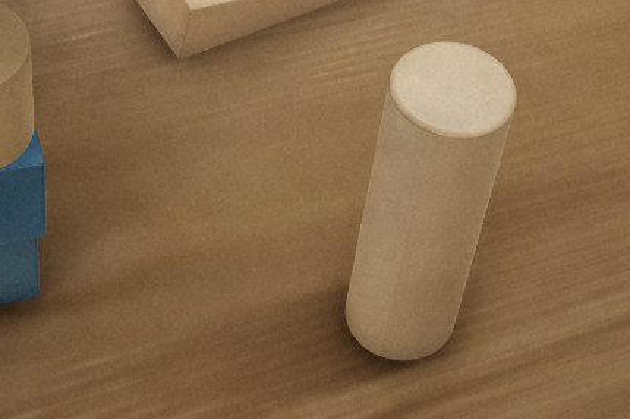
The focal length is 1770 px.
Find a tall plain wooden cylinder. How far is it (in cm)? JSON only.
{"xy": [413, 157], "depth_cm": 40.2}
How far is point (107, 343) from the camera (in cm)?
45.4
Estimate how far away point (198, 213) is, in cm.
48.5
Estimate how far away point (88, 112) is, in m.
0.503
